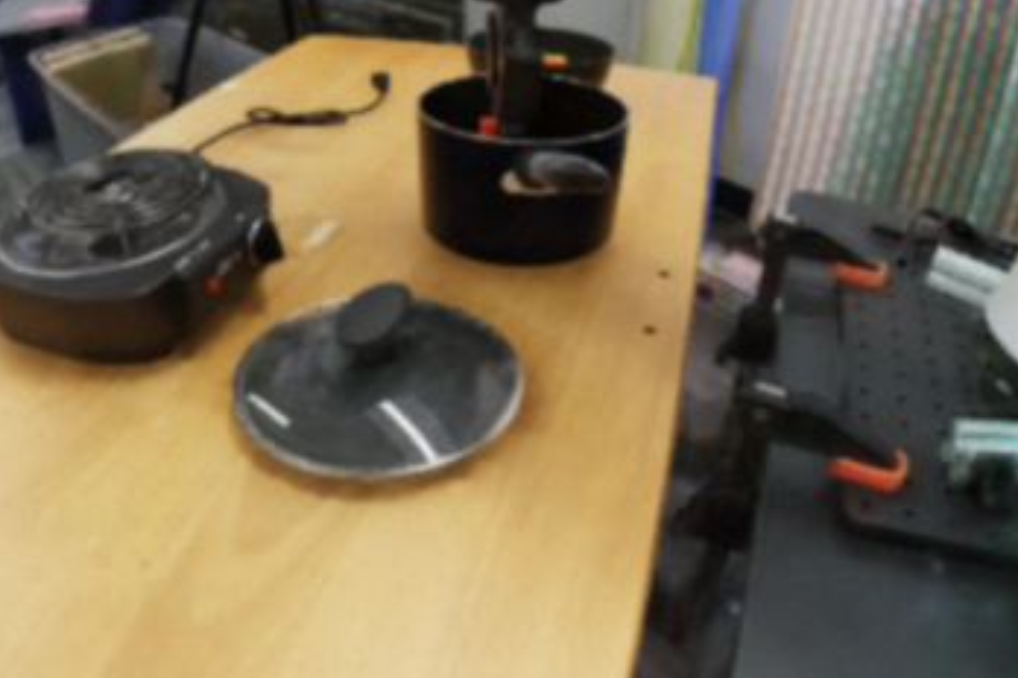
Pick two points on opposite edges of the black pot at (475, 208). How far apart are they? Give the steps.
Real size ~ 15.2 cm
Edges: (418, 167), (622, 175)
Apparent size = sqrt((622 - 418)**2 + (175 - 167)**2) = 204 px
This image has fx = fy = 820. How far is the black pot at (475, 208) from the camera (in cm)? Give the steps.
Depth = focal length * real size / apparent size = 820 * 15.2 / 204 = 61.1 cm
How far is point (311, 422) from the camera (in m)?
0.43
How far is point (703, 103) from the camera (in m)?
0.96
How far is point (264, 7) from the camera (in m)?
2.08
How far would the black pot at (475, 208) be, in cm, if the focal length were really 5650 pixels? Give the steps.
Depth = focal length * real size / apparent size = 5650 * 15.2 / 204 = 421.0 cm
